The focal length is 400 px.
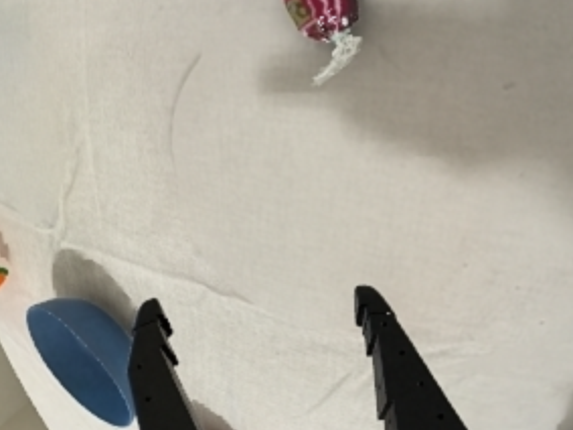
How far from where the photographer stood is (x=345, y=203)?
17.3cm

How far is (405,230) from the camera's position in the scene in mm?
166

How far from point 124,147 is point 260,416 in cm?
21.0

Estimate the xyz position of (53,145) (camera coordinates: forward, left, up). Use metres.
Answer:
(0.247, 0.167, 0.049)

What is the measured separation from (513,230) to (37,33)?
0.30 m

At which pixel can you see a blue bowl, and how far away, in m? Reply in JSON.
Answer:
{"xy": [73, 355], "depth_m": 0.329}

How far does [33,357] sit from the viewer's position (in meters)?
0.46

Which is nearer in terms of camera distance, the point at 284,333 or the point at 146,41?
the point at 146,41

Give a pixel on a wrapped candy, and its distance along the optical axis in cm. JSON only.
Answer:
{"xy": [322, 13], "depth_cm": 12.9}

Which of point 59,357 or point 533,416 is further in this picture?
point 59,357

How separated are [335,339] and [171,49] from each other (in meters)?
0.17

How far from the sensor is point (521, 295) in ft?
0.51

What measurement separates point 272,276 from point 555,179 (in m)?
0.14

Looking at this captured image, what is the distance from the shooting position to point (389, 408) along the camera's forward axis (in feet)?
0.29

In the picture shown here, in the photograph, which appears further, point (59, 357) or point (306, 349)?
point (59, 357)

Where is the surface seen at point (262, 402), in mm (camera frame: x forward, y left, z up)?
(259, 18, -133)

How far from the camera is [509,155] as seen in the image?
0.445ft

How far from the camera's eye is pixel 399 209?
164mm

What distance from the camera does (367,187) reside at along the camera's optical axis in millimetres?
166
